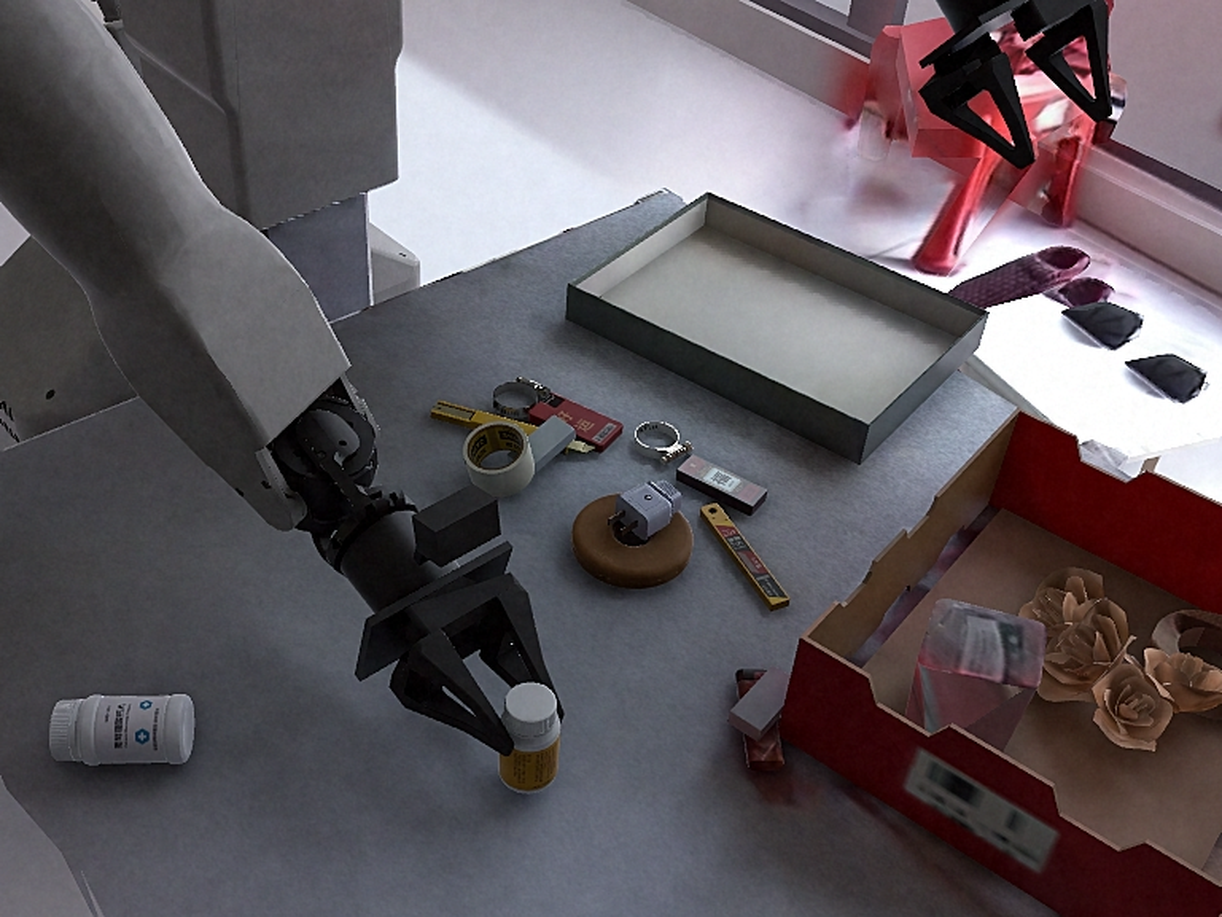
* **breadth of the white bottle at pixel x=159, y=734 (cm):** 3.8
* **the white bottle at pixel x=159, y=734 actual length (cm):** 6.9
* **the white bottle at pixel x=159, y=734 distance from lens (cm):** 78.9
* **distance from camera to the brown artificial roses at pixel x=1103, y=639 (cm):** 88.5
